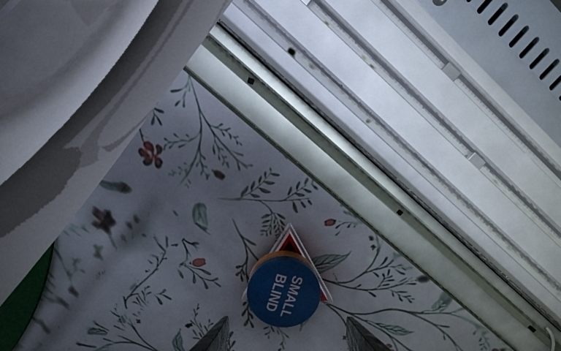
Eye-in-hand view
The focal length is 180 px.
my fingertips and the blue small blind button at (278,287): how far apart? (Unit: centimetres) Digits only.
2.2
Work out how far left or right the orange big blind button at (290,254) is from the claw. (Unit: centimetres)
0.3 right
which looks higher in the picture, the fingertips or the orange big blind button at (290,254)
the orange big blind button at (290,254)
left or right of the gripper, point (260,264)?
left
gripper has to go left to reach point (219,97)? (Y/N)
Y
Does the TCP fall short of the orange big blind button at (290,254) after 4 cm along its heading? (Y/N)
N
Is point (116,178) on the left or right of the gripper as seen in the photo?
left
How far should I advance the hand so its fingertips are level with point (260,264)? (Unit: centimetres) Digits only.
2.3
